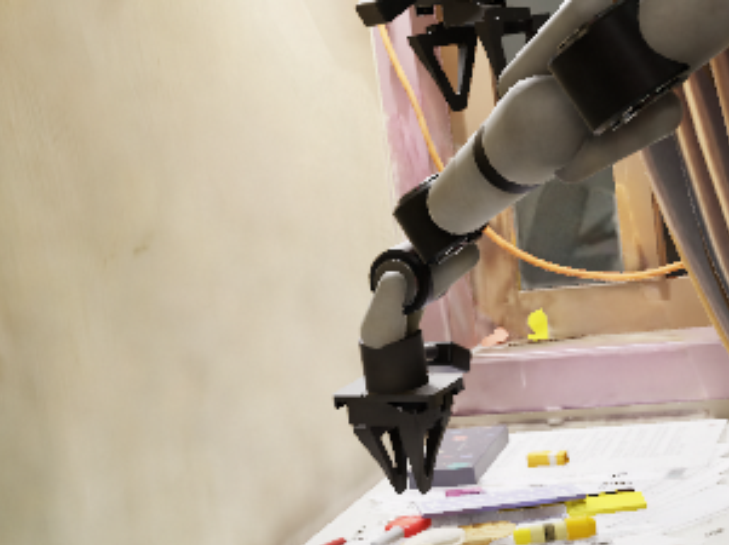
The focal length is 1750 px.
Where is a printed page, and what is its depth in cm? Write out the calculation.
Position in the image: (611, 444)
Endpoints: (499, 456), (716, 441)
Size in the image = √((716 - 499)² + (456 - 441)²) = 218 px
Actual size ≈ 23.3 cm
Depth = focal length × actual size / size in the image = 1750 × 23.3 / 218 = 187.0 cm
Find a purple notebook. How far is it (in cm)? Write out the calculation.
Position in the image: (429, 509)
Endpoints: (416, 510), (581, 490)
Size in the image = √((581 - 416)² + (510 - 490)²) = 166 px
Actual size ≈ 15.9 cm
Depth = focal length × actual size / size in the image = 1750 × 15.9 / 166 = 167.6 cm
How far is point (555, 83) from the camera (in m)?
1.240
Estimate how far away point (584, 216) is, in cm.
205.8
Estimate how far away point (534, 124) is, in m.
1.236
